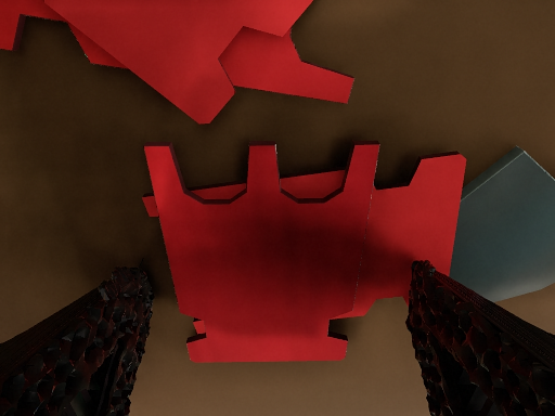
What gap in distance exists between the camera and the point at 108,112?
0.08m

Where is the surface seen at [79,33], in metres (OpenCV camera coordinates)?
(-0.036, -0.032, 0.066)

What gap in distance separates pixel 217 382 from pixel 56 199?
0.08 metres

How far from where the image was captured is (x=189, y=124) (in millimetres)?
79

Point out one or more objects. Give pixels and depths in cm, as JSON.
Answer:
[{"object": "red component", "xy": [278, 265], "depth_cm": 9.4}]

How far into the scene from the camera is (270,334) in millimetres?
109

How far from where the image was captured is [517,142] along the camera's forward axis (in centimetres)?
8.7

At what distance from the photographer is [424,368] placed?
0.09 meters

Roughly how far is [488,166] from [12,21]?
4.14 inches

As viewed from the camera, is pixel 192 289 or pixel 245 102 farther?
pixel 192 289

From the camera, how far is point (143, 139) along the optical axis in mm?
80

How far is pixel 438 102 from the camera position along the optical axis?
0.08 meters

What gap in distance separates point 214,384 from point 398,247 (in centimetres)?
8.4

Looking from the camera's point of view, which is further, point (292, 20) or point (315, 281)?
point (315, 281)

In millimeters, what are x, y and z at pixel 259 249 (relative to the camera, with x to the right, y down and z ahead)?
(-5, 11, 91)

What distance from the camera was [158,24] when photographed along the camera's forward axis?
6.4 centimetres

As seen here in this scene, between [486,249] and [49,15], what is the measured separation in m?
0.11

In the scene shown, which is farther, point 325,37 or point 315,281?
point 315,281
